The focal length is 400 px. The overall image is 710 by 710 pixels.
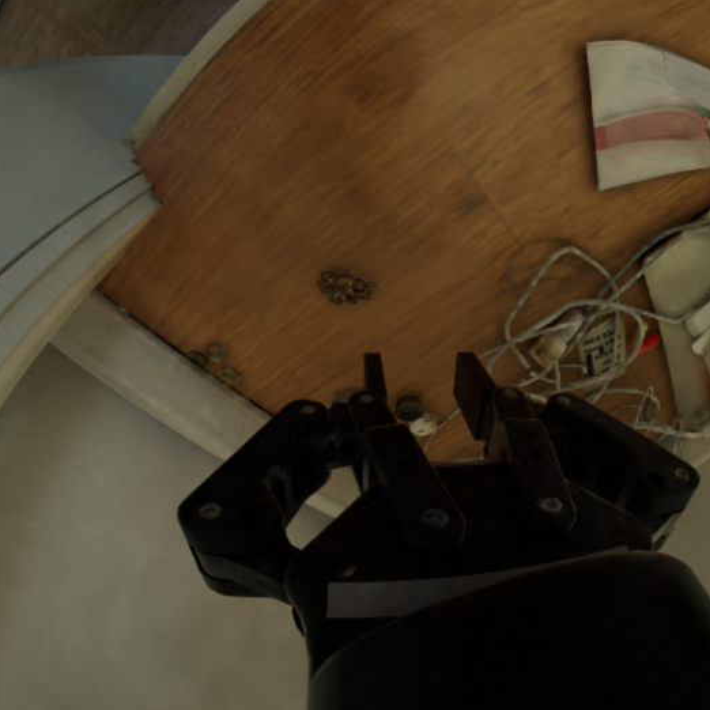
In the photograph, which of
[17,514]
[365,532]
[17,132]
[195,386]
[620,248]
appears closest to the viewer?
[365,532]

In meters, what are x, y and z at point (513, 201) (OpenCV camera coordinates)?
(0.103, -0.100, 0.231)

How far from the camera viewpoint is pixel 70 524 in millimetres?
180

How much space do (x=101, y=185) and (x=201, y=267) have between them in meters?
0.098

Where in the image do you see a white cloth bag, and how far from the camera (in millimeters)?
(630, 131), 183 millimeters

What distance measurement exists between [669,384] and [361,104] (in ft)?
1.358

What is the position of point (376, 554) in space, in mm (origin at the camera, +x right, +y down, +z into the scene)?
(4, 39, 71)

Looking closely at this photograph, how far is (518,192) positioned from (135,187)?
243mm

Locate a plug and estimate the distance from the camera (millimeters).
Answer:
(546,346), 286 millimeters

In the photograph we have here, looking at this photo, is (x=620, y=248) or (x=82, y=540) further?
(x=620, y=248)

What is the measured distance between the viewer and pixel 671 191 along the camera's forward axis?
0.212m

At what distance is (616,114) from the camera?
0.178m

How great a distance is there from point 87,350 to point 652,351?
1.590ft

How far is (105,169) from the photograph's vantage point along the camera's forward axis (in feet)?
0.605

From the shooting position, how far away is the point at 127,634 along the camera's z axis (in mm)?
166

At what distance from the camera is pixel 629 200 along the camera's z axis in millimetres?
222

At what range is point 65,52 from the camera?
2.036 feet

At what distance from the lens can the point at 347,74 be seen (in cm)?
18.3

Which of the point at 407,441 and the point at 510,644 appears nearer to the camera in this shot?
the point at 510,644
